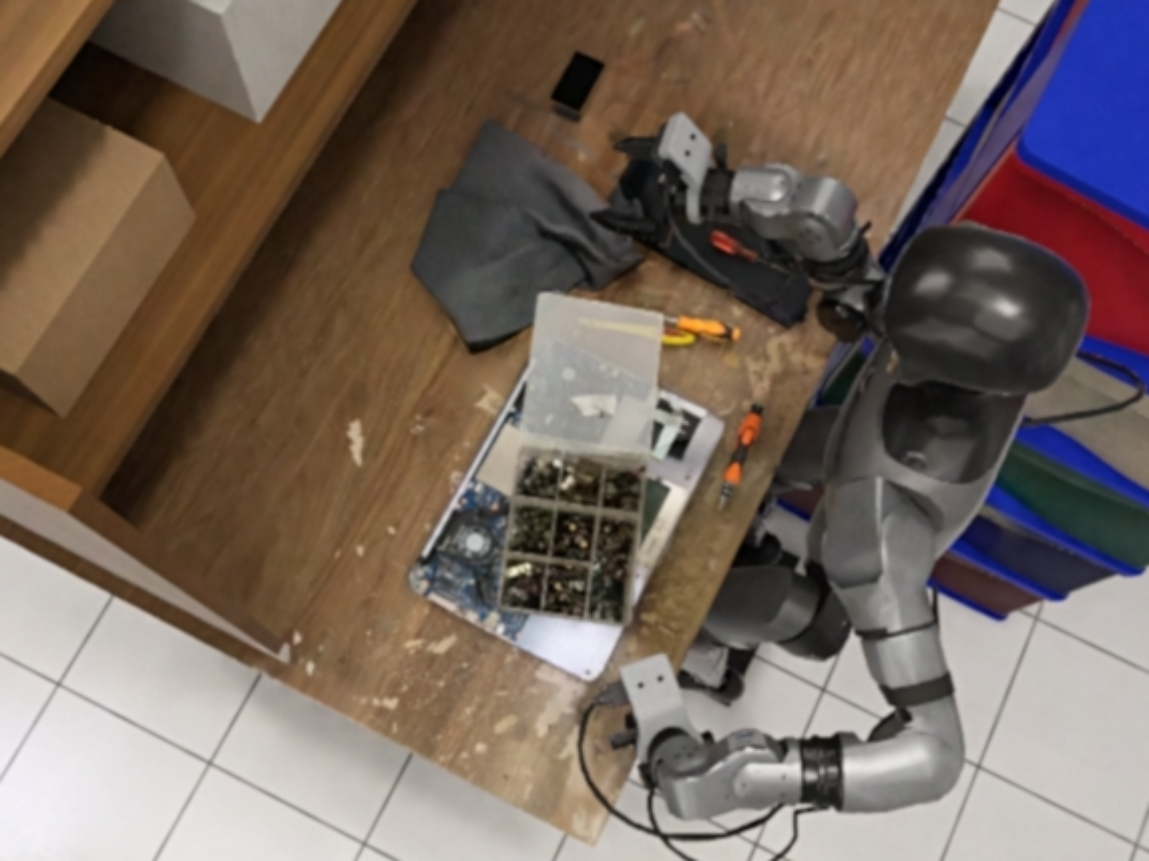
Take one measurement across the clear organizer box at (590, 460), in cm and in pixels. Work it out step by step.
Actual size ≈ 14.5 cm
Opposite edges: (518, 451), (646, 467)
Apparent size = √((646 − 518)² + (467 − 451)²) = 129 px
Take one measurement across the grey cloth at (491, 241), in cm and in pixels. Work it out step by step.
Actual size ≈ 22.1 cm
Opposite edges: (425, 287), (582, 179)
Apparent size = √((582 − 425)² + (287 − 179)²) = 191 px
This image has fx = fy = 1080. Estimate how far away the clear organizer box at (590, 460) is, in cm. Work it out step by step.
Depth = focal length × actual size ÷ apparent size = 1080 × 14.5 ÷ 129 = 121.4 cm
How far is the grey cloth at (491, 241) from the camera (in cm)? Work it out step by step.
Depth = focal length × actual size ÷ apparent size = 1080 × 22.1 ÷ 191 = 125.0 cm
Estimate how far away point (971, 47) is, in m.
1.38
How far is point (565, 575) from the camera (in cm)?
117.7
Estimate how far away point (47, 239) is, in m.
0.78
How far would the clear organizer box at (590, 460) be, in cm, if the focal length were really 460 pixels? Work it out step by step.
Depth = focal length × actual size ÷ apparent size = 460 × 14.5 ÷ 129 = 51.7 cm
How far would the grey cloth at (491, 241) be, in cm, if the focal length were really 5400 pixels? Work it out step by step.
Depth = focal length × actual size ÷ apparent size = 5400 × 22.1 ÷ 191 = 624.8 cm
